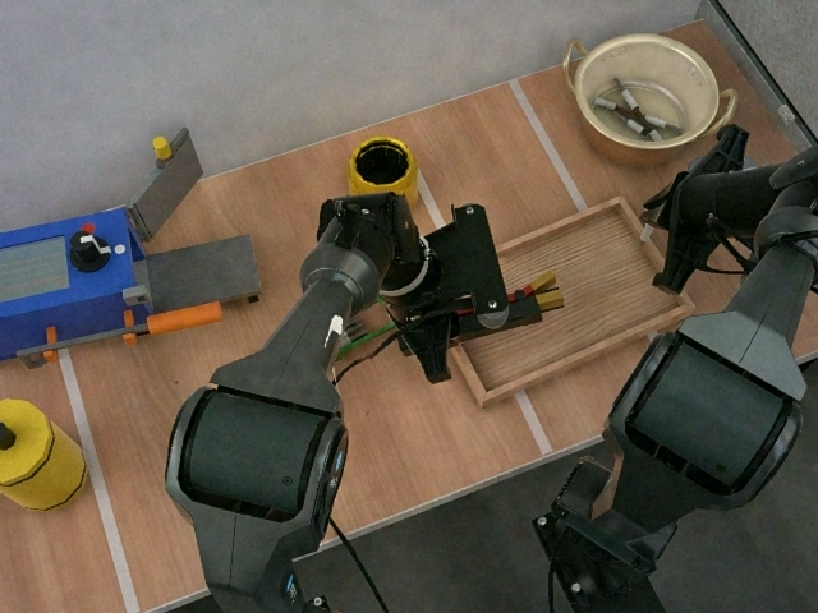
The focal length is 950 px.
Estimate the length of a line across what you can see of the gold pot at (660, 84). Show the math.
Actual size ≈ 17.4 cm
Edge pixels: (579, 104), (736, 91)
Apparent size = √((736 − 579)² + (104 − 91)²) = 158 px
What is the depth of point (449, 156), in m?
1.15
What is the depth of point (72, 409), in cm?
101.1
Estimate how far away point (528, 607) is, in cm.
163.3
